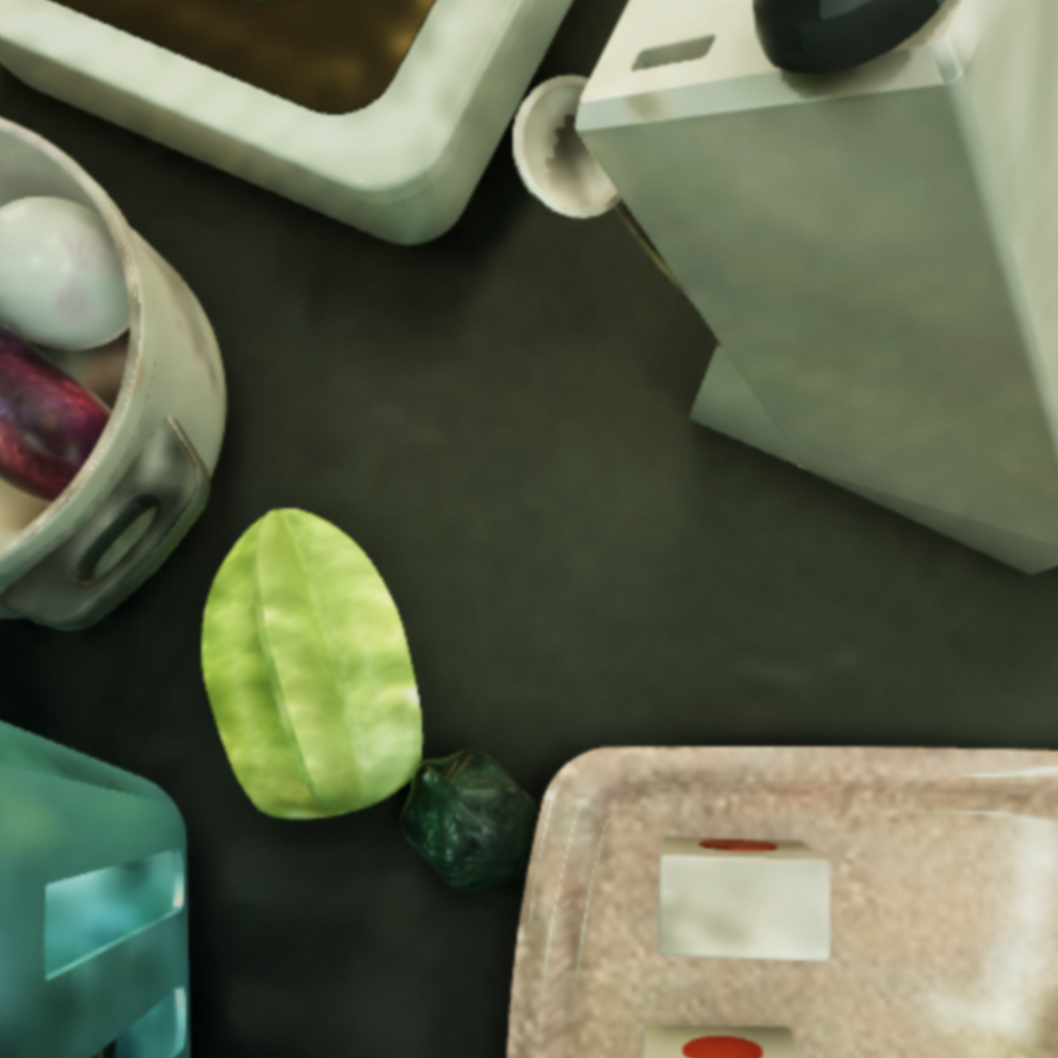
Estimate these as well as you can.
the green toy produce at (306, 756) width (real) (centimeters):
4.7
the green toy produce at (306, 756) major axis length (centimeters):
7.1
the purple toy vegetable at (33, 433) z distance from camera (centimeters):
21.0
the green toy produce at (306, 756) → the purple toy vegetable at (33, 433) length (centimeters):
10.3
